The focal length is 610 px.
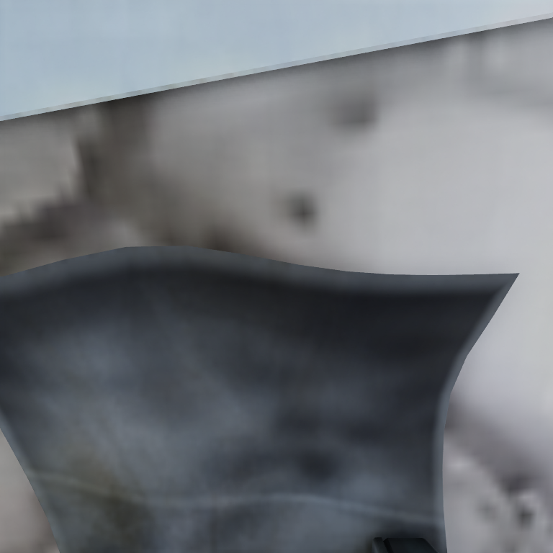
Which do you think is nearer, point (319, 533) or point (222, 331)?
point (222, 331)

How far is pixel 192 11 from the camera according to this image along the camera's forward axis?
0.072 meters

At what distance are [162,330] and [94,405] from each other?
0.49 inches

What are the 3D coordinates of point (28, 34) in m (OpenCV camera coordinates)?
(-0.029, -0.029, 0.072)

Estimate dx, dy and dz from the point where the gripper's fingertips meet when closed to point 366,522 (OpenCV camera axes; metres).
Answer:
(0.016, -0.009, -0.013)

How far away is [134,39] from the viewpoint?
73 mm

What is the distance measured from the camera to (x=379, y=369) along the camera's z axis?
0.222 feet

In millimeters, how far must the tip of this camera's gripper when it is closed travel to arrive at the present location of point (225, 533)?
19

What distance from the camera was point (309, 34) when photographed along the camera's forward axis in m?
0.073

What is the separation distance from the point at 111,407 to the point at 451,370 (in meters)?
0.038

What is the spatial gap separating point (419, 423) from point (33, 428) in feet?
0.147

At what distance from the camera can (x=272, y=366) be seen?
0.065 metres

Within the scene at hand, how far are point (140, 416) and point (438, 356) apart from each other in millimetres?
34

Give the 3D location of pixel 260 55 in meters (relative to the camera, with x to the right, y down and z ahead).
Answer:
(-0.002, -0.027, 0.074)

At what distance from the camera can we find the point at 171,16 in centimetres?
7.2

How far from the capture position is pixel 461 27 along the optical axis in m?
0.073

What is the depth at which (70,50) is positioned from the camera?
2.88 inches

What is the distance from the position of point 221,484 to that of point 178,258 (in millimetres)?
33

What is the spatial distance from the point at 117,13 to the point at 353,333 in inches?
1.82

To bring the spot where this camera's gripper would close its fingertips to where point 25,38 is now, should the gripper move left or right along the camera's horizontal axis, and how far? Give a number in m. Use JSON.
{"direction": "left", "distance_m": 0.026}

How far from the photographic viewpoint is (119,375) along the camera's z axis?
64 mm

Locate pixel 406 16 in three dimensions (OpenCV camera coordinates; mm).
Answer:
(15, -31, 72)
